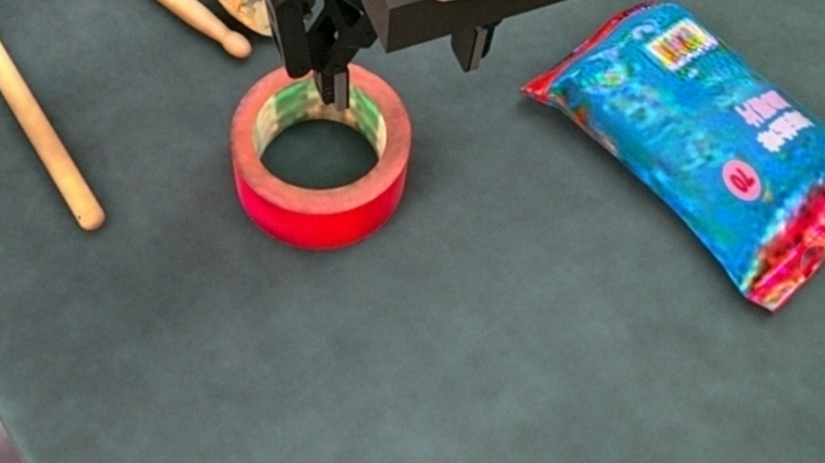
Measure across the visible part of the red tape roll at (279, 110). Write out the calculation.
Physical span ~ 9.7 cm
Edges: (233, 160), (409, 152)
Apparent span = sqrt((409 - 233)**2 + (160 - 152)**2) = 176 px
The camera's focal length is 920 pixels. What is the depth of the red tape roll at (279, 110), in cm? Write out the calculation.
Distance = focal length * physical span / apparent span = 920 * 9.7 / 176 = 50.7 cm
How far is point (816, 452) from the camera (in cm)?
46.8
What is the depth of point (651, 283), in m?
0.515
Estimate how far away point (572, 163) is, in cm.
55.3
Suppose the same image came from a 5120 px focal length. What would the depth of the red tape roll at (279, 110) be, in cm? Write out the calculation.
Distance = focal length * physical span / apparent span = 5120 * 9.7 / 176 = 282.2 cm
